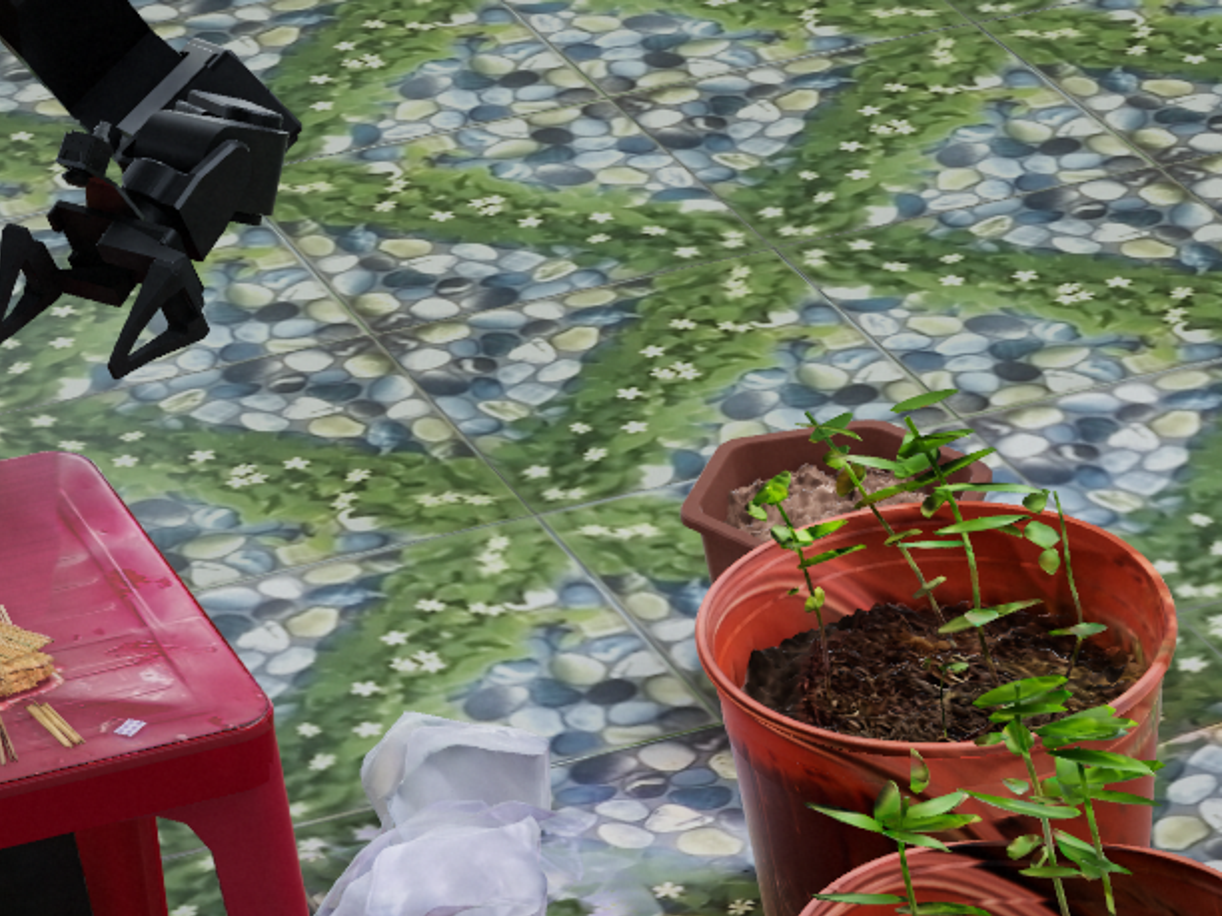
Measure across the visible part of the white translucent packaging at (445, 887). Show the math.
True span ~ 17.7 cm
Edge pixels: (335, 883), (564, 893)
Span in the image = sqrt((564 - 335)**2 + (893 - 883)**2) = 229 px
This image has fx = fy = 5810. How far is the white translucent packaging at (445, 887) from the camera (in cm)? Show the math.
Distance from the camera = focal length * true span / span in the image = 5810 * 17.7 / 229 = 449.1 cm
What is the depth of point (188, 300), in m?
3.820
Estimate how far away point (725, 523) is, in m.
4.515
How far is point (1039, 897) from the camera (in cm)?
393.4
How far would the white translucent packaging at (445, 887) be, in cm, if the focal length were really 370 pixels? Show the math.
Distance from the camera = focal length * true span / span in the image = 370 * 17.7 / 229 = 28.6 cm
